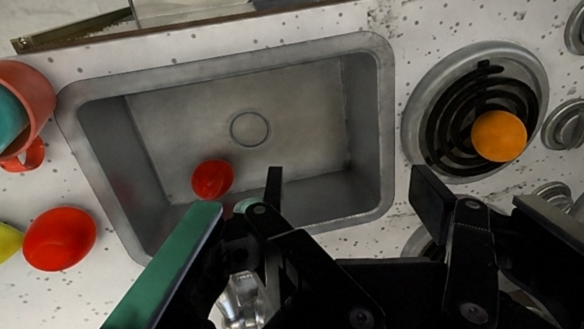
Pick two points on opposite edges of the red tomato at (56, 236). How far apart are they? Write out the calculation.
Physical size ~ 4.6 cm
Opposite edges: (37, 217), (80, 260)
Size in the image = sqrt((80 - 37)**2 + (260 - 217)**2) = 61 px
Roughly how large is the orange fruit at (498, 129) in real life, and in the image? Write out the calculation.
Physical size ~ 4.1 cm
Opposite edges: (498, 109), (498, 161)
Size in the image = 161 - 109 = 52 px
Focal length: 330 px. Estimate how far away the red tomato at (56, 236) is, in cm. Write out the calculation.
Depth = focal length * physical size / size in the image = 330 * 4.6 / 61 = 24.9 cm
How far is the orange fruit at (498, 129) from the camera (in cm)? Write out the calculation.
Depth = focal length * physical size / size in the image = 330 * 4.1 / 52 = 26.0 cm
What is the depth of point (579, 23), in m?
0.264
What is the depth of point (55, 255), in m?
0.239
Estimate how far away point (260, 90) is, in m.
0.318
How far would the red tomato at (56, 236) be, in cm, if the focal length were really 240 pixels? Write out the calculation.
Depth = focal length * physical size / size in the image = 240 * 4.6 / 61 = 18.1 cm
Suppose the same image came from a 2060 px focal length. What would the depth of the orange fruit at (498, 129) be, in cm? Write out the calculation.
Depth = focal length * physical size / size in the image = 2060 * 4.1 / 52 = 162.4 cm
